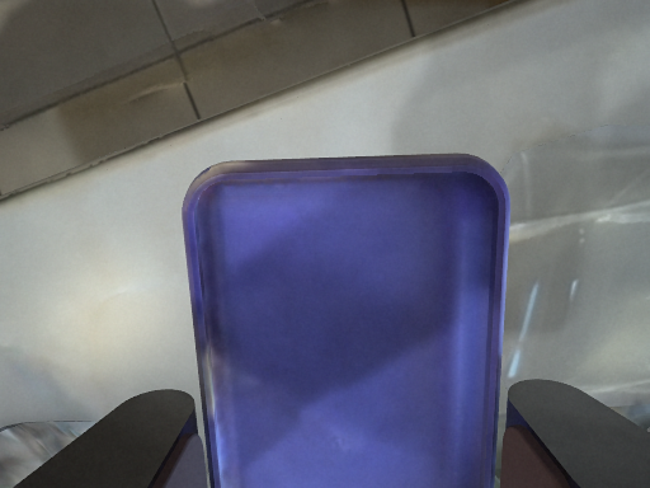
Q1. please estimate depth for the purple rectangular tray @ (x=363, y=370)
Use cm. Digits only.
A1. 13.4

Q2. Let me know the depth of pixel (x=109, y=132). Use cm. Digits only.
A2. 101.9

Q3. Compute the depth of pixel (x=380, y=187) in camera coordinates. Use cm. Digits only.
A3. 12.2

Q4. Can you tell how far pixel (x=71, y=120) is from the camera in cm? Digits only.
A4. 101.3

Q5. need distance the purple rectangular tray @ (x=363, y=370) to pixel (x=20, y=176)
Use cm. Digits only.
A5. 113.6

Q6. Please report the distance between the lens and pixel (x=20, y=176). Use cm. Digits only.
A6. 104.0

